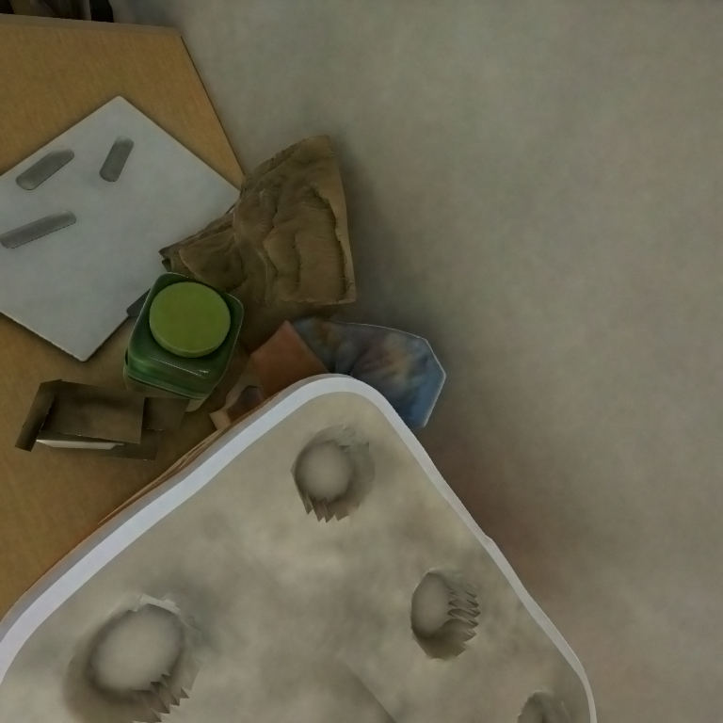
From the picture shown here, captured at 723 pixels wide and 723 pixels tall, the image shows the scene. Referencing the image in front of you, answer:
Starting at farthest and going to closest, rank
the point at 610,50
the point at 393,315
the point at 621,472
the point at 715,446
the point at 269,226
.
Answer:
1. the point at 393,315
2. the point at 269,226
3. the point at 621,472
4. the point at 715,446
5. the point at 610,50

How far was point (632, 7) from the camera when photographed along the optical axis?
195 mm

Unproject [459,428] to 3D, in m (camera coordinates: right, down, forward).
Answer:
(0.097, 0.066, 0.401)

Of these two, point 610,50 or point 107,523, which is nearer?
point 107,523

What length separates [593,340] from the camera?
265 millimetres

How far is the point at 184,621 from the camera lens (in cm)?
18.2

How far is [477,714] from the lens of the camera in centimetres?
22.5

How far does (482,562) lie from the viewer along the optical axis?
0.251 meters

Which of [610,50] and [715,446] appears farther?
[715,446]

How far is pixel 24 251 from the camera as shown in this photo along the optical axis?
42.5cm

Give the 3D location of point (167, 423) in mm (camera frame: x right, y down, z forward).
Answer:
(-177, 56, 372)

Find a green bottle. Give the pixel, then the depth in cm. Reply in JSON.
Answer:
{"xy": [207, 320], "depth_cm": 31.4}

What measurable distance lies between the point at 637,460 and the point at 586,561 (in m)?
0.116

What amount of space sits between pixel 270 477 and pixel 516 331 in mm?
210

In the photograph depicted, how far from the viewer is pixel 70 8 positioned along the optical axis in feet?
3.064

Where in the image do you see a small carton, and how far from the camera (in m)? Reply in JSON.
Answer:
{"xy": [103, 421], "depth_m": 0.335}

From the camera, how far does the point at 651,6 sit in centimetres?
19.0

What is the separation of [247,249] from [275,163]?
8.8 centimetres

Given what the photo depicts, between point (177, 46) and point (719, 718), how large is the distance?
3.015 feet
